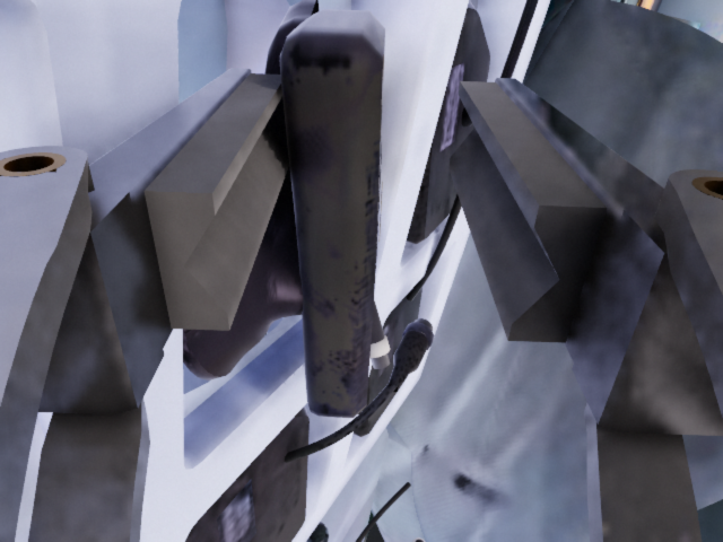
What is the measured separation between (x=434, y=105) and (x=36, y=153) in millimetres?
178

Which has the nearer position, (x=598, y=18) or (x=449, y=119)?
(x=449, y=119)

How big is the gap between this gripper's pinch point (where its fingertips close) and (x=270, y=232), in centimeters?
3.7

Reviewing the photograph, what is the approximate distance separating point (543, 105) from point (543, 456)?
2.361 ft

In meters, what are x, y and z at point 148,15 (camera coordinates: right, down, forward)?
(-0.032, -0.038, 0.079)

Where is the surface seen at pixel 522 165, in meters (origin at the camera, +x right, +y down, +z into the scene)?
(0.021, -0.014, 0.069)

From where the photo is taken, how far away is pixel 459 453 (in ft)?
2.28

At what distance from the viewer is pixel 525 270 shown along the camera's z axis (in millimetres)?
70

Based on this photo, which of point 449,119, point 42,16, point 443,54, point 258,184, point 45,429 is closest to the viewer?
point 42,16

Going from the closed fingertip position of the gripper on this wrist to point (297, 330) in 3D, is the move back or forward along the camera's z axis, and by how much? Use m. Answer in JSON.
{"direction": "forward", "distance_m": 0.095}

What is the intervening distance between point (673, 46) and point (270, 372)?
575mm

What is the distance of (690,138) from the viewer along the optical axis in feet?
1.78

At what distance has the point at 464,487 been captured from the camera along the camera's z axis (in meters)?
0.72

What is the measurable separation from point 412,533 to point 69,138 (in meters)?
0.79

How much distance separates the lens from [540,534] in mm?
733

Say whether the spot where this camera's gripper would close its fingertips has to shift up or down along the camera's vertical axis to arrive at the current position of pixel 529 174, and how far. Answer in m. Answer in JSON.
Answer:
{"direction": "down", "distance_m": 0.020}

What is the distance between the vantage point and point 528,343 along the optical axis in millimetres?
617

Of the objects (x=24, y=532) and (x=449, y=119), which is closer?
(x=24, y=532)

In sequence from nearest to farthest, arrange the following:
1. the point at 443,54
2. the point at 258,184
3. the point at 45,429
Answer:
the point at 258,184 → the point at 45,429 → the point at 443,54

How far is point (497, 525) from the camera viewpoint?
738 millimetres

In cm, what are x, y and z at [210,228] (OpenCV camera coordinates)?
(-2.1, -0.6, 7.3)

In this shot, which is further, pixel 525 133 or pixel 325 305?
pixel 325 305

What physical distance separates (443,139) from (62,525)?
9.26 inches

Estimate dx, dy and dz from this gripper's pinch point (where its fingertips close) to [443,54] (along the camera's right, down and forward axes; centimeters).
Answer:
(2.8, -4.7, 7.9)

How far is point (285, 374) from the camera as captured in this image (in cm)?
19.0

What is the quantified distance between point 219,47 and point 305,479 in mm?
219

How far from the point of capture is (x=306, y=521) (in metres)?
0.32
